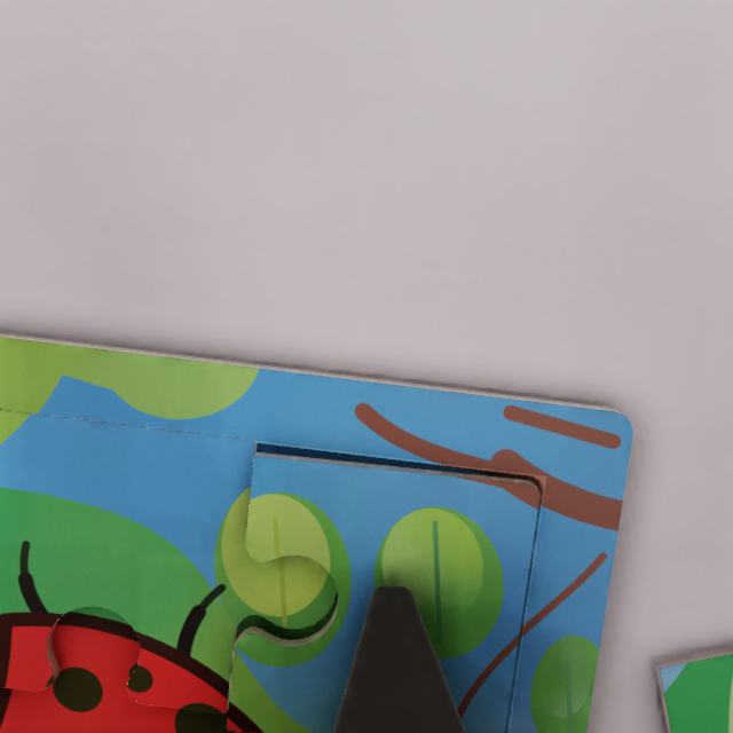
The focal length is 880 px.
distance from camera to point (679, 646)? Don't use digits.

One hundred thirty-four millimetres.

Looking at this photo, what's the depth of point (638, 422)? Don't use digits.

One hundred thirty millimetres.

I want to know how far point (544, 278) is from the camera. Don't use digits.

One hundred twenty-eight millimetres.

